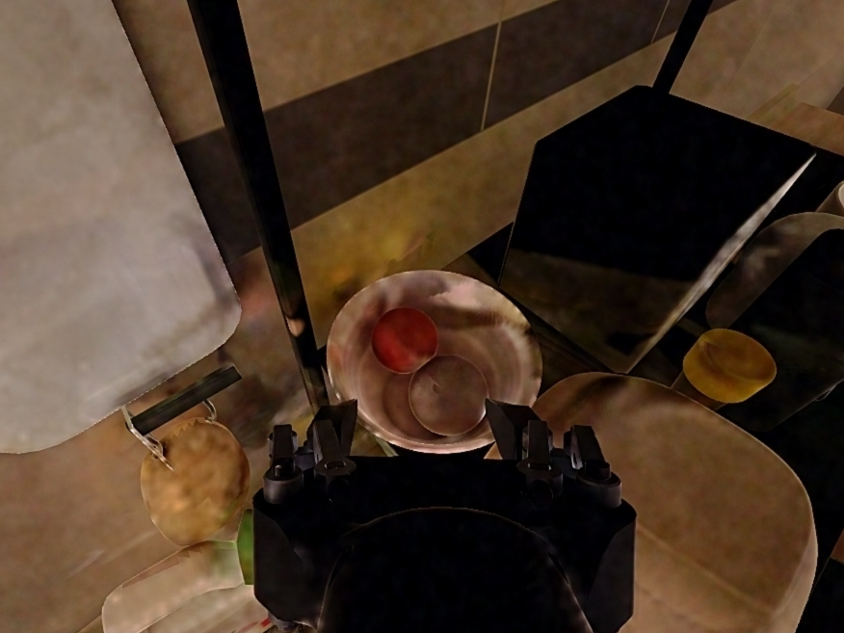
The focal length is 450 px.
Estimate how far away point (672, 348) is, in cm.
37.2
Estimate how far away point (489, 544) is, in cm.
7.4
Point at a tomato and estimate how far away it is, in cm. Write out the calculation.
Pixel: (407, 342)
Edge pixels: (380, 363), (428, 316)
Span in pixels = √((428 − 380)² + (363 − 316)²) = 67 px
Real span ≈ 4.8 cm
Depth = focal length × real span ÷ span in pixels = 450 × 4.8 ÷ 67 = 32.2 cm
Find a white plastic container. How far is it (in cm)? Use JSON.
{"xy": [141, 615], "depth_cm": 32.9}
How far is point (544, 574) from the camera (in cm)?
7.3
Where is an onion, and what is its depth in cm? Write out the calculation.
Pixel: (451, 406)
Edge pixels: (448, 354), (448, 435)
Span in pixels = 435 − 354 = 81 px
Real span ≈ 5.3 cm
Depth = focal length × real span ÷ span in pixels = 450 × 5.3 ÷ 81 = 29.4 cm
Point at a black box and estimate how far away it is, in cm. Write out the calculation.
Pixel: (602, 196)
Edge pixels: (552, 133), (723, 270)
Span in pixels = √((723 − 552)² + (270 − 133)²) = 219 px
Real span ≈ 15.2 cm
Depth = focal length × real span ÷ span in pixels = 450 × 15.2 ÷ 219 = 31.2 cm
